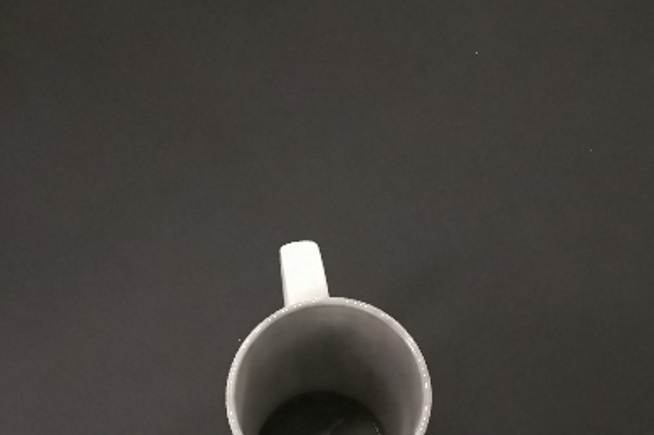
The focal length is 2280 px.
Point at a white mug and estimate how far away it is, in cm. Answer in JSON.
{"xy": [290, 407], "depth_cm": 107.1}
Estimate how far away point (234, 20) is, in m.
1.112
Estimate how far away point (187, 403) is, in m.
1.080
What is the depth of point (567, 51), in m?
1.098
